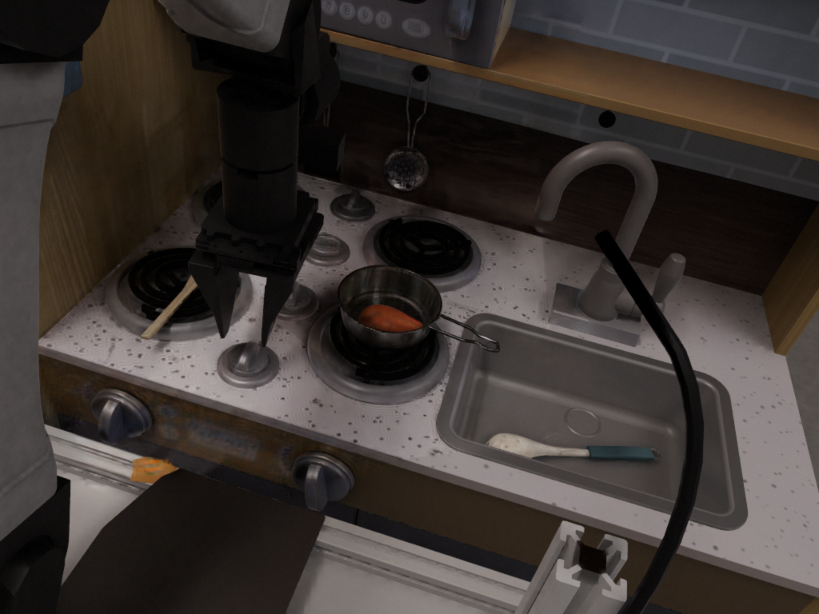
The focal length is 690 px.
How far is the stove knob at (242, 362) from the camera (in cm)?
59.1
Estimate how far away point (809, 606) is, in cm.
54.4
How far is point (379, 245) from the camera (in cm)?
75.2
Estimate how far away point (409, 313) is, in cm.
66.6
